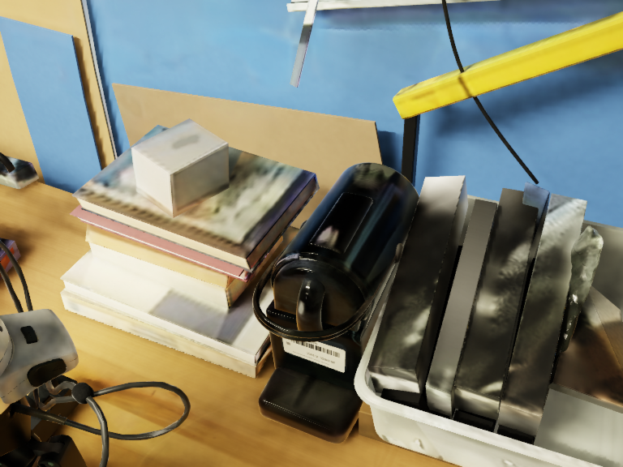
In camera coordinates, the spot at pixel (320, 189) has a depth of 124.3 cm.
Looking at the pink book near (80, 215) and the spot at pixel (540, 321), what sits nearer the lens is the spot at pixel (540, 321).
The white small box near (172, 175) appears at a camera distance of 78.3 cm.
Measured from the camera, the spot at pixel (381, 194) is 76.4 cm away.
Measured from the camera, the closer of the spot at pixel (243, 177) and the spot at pixel (478, 266) is the spot at pixel (478, 266).
The spot at pixel (532, 228) is at a depth of 76.8 cm.
The distance between the lens and the spot at pixel (350, 182) is 77.6 cm.
